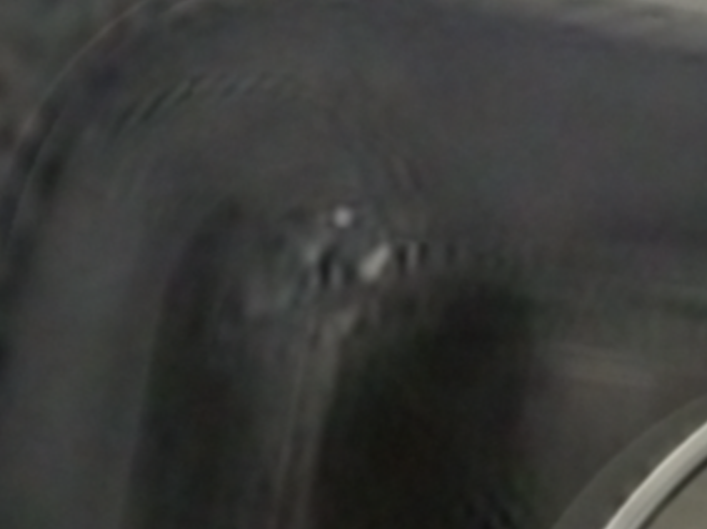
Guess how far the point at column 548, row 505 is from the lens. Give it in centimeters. 16
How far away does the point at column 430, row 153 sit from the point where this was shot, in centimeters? 13
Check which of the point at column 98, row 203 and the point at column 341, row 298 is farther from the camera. point at column 341, row 298
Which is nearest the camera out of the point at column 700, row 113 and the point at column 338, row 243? point at column 700, row 113
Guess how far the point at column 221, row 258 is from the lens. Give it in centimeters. 15
